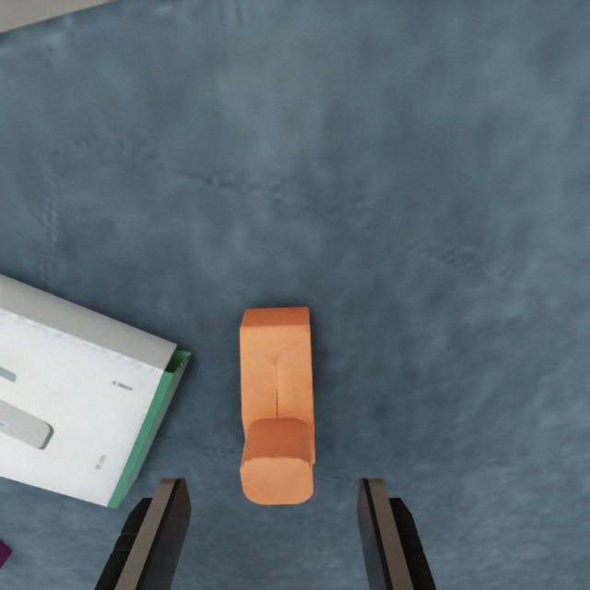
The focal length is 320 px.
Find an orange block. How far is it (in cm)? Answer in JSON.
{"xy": [274, 374], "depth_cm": 13.7}
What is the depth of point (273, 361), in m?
0.138
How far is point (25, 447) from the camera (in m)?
0.167
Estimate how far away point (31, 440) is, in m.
0.165
